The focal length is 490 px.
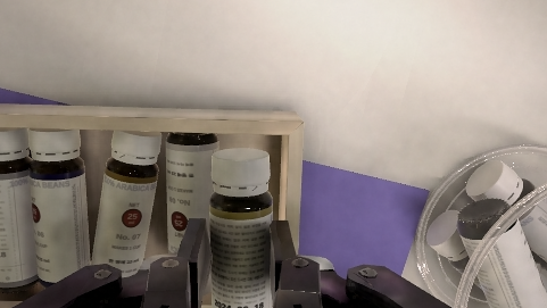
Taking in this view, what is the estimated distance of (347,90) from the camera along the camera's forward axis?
0.779ft

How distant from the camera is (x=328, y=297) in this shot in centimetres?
14.0

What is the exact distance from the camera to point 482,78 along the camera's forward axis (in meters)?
0.239

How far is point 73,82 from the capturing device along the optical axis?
23.1cm

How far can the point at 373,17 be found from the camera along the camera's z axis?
23.0 centimetres

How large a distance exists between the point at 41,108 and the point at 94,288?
120mm

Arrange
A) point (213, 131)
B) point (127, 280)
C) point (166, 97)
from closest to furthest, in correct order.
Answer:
1. point (127, 280)
2. point (213, 131)
3. point (166, 97)

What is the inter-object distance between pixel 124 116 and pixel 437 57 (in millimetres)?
145

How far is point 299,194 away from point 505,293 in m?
0.097

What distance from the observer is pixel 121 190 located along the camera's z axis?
0.216 meters

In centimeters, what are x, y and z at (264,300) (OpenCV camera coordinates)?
(-0.4, 5.6, 18.8)

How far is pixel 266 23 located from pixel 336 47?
3.4cm

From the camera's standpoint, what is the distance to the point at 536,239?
9.22 inches

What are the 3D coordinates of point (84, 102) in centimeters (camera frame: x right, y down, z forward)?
(-9.0, -2.4, 23.3)

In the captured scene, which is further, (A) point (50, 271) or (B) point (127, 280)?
(A) point (50, 271)

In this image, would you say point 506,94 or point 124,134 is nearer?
point 124,134

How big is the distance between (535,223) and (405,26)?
107mm

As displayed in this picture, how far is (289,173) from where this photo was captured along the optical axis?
216mm

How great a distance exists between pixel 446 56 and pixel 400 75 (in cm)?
2.2

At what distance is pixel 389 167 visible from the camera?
0.248 metres

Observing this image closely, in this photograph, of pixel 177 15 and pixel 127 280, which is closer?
pixel 127 280

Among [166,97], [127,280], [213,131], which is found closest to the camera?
[127,280]

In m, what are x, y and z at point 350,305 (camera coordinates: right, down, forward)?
(0.021, 0.042, 0.138)
